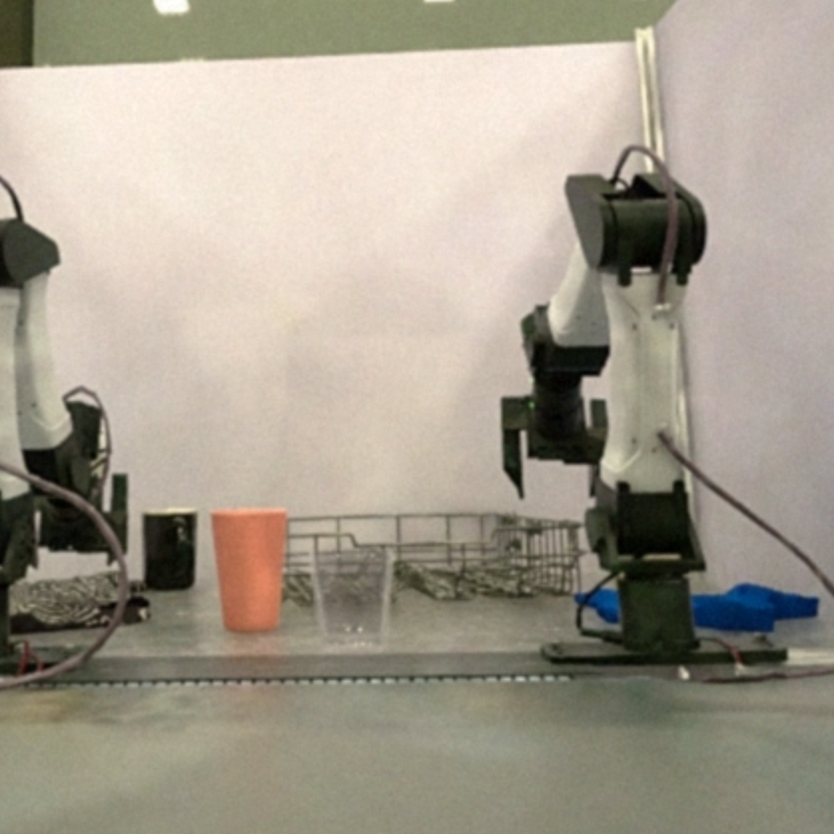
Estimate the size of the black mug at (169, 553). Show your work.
Real size ≈ 12.1 cm
Endpoints: (169, 508), (169, 592)
Size in pixels = 592 - 508 = 84 px
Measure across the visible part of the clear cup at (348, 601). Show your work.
Real size ≈ 7.7 cm
Endpoints: (313, 601), (391, 601)
Size in pixels = 391 - 313 = 78 px
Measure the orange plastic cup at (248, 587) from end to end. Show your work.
Real size ≈ 13.4 cm
Endpoints: (248, 508), (248, 631)
Size in pixels = 631 - 508 = 123 px
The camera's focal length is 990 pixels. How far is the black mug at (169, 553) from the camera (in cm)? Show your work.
Distance from the camera = focal length * real size / size in pixels = 990 * 12.1 / 84 = 142.6 cm
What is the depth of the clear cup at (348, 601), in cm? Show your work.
Distance from the camera = focal length * real size / size in pixels = 990 * 7.7 / 78 = 97.7 cm
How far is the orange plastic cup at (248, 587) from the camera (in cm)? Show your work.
Distance from the camera = focal length * real size / size in pixels = 990 * 13.4 / 123 = 107.9 cm
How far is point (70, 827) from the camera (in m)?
0.492
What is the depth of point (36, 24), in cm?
202.5
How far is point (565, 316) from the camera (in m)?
1.061
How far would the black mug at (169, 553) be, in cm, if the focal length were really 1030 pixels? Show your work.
Distance from the camera = focal length * real size / size in pixels = 1030 * 12.1 / 84 = 148.4 cm
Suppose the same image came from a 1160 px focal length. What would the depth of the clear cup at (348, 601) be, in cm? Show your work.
Distance from the camera = focal length * real size / size in pixels = 1160 * 7.7 / 78 = 114.5 cm
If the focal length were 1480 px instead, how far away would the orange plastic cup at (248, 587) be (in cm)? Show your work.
Distance from the camera = focal length * real size / size in pixels = 1480 * 13.4 / 123 = 161.2 cm
